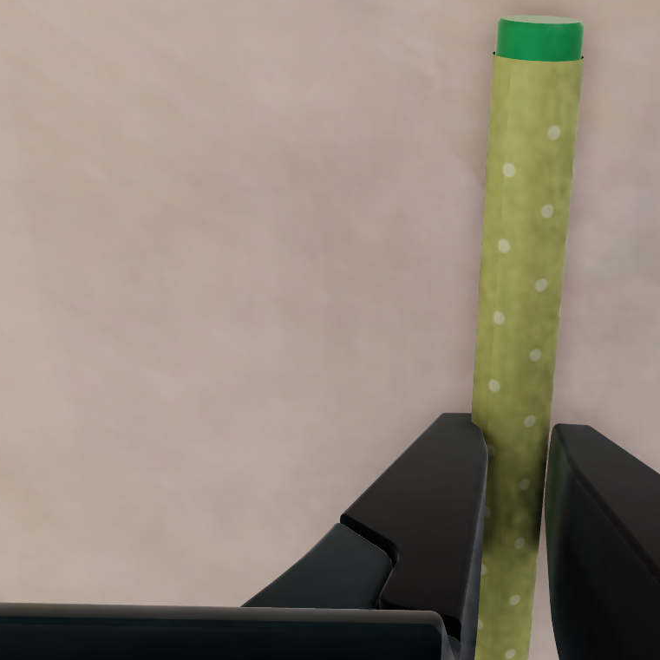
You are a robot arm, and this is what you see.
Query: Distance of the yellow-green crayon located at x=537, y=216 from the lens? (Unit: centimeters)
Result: Estimated at 9.6 centimeters.
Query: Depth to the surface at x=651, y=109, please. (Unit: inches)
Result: 5.0 inches, roughly.
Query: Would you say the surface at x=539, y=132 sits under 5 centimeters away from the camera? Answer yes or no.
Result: No.
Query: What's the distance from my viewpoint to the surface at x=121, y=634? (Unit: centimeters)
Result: Roughly 4.0 centimeters.
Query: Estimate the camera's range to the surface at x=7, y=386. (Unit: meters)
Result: Roughly 0.145 meters.
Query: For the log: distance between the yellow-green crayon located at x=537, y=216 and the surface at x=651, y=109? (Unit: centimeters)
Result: Estimated: 3.9 centimeters.
